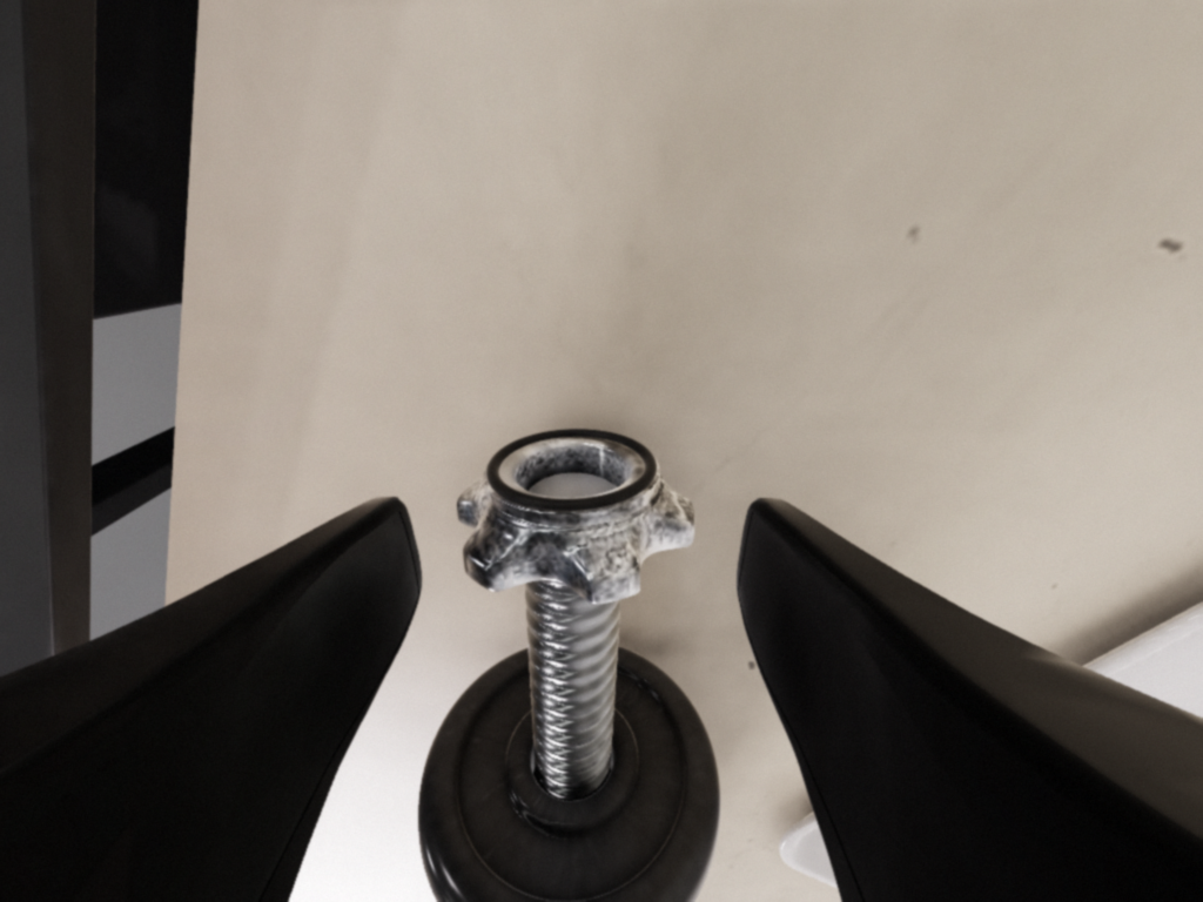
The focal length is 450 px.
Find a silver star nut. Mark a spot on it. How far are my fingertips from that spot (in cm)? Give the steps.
Where the fingertips would meet: at (577, 553), depth ≈ 8.8 cm
Silver star nut: at (623, 519), depth ≈ 8.7 cm
Ahead = object depth - fingertip depth = 8.7 - 8.8 = -0.1 cm
Right of the fingertips ≈ 0.9 cm
Down from the fingertips ≈ -0.7 cm
Straight-line distance = √(ahead² + right² + down²) = √((-0.1)² + 0.9² + (-0.7)²) = 1.1 cm
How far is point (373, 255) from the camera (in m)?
0.123
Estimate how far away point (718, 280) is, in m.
0.126
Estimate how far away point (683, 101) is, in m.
0.108
